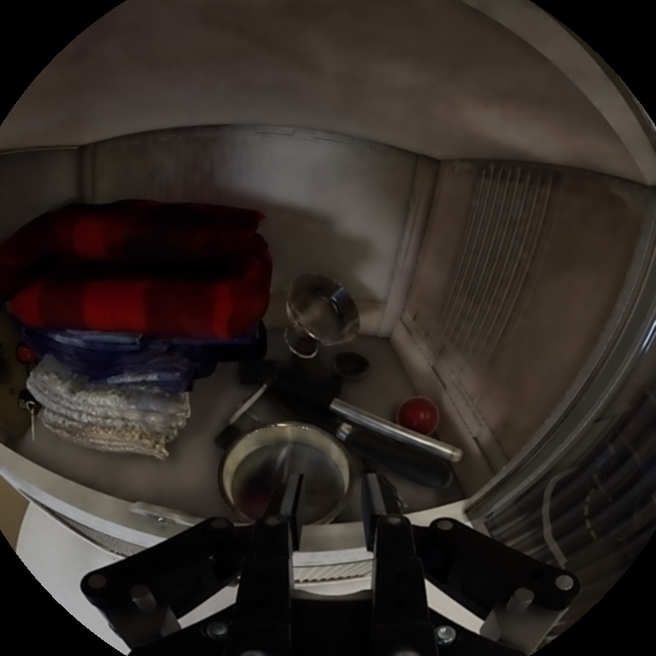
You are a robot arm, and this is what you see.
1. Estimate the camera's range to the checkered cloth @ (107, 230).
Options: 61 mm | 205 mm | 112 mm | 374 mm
112 mm
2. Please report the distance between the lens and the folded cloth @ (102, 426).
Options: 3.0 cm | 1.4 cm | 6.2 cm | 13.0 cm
13.0 cm
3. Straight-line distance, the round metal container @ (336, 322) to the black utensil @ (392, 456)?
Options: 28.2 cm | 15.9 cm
15.9 cm
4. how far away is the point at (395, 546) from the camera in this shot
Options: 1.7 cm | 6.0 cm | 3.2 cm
6.0 cm
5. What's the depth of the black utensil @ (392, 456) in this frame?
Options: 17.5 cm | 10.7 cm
17.5 cm
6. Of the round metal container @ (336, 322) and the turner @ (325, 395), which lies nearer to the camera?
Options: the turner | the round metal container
the turner
